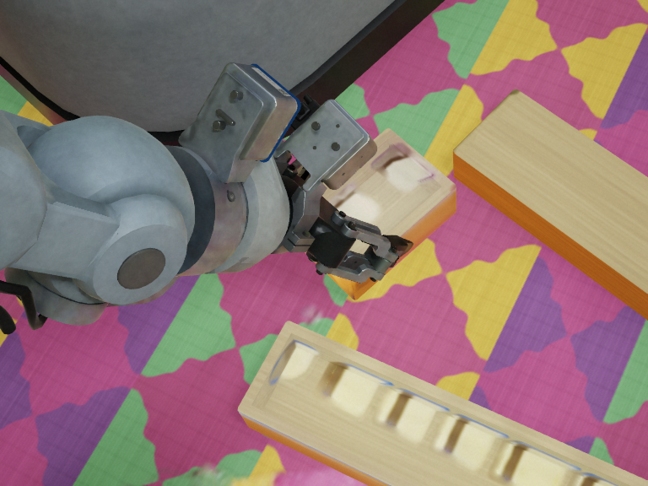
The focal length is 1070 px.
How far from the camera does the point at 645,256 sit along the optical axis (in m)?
0.77

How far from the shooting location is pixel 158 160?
540 millimetres

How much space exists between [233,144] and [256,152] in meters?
0.01

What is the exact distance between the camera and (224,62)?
28.71 inches

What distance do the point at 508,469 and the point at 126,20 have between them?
0.40m

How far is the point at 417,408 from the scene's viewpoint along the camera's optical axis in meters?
0.77

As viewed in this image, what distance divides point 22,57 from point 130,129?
263 millimetres

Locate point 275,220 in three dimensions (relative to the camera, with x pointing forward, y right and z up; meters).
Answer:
(0.637, -0.029, 0.013)

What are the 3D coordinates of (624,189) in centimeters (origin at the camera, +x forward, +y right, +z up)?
(79.4, 22.4, 4.0)

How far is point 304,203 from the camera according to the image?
2.202 feet

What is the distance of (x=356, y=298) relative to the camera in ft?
2.62

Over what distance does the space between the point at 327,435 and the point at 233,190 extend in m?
0.24

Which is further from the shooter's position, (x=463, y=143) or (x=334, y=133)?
(x=463, y=143)

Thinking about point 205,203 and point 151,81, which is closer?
point 205,203

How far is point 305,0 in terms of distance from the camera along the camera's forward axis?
2.394 ft

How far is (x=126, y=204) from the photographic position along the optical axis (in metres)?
0.52

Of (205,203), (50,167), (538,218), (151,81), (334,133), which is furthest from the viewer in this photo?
(538,218)
